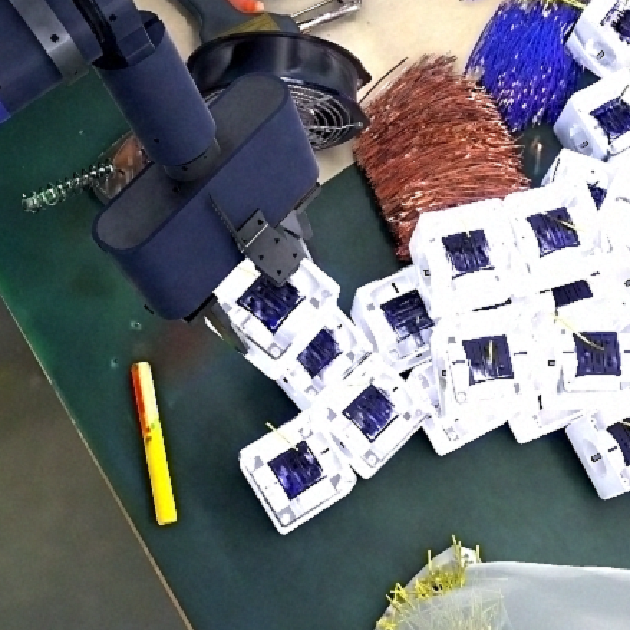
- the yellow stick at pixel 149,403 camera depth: 98 cm
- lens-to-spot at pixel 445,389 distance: 91 cm
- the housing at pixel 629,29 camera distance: 108 cm
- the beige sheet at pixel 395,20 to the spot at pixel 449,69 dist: 8 cm
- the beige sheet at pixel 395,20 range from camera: 113 cm
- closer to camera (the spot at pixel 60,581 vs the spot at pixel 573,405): the spot at pixel 573,405
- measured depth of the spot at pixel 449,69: 111 cm
